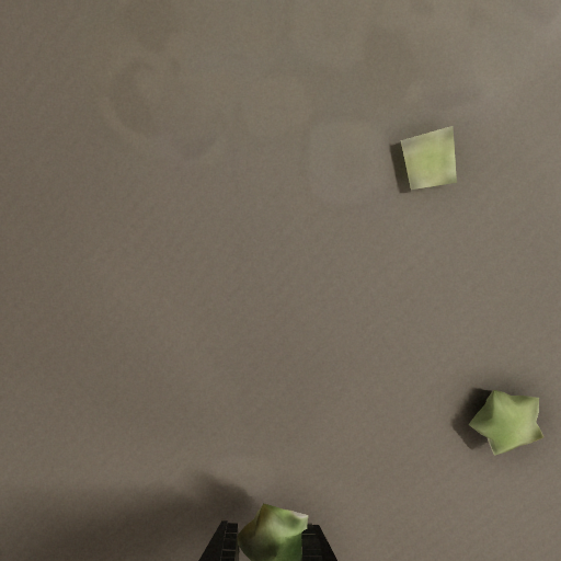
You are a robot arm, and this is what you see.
The picture puts the paper offcut at a depth of 9.5 cm.
For a straight-on approach to the paper star near x=516, y=413, shift the end effector 5.3 cm to the right and 2.3 cm up.
Aligning the fingers with the paper offcut, as seen in the wrist camera, takes a vertical move of 7.7 cm up.
The approach-axis offset between the TCP and the paper star near x=516, y=413 is 0.6 cm.
Lining my fingers up with the paper offcut takes a sideways move of 2.9 cm to the right.
